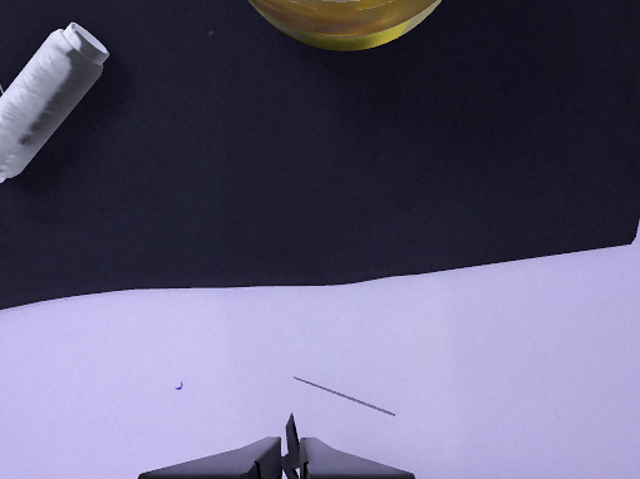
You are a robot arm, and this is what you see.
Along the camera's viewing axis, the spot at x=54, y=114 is 7.4 inches out.
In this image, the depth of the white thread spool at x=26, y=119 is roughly 7.3 inches.
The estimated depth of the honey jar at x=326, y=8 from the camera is 5.1 inches.
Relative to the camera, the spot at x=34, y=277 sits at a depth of 8.4 inches.
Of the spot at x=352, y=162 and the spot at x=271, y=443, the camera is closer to the spot at x=271, y=443.
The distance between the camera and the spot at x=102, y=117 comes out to 7.9 inches.
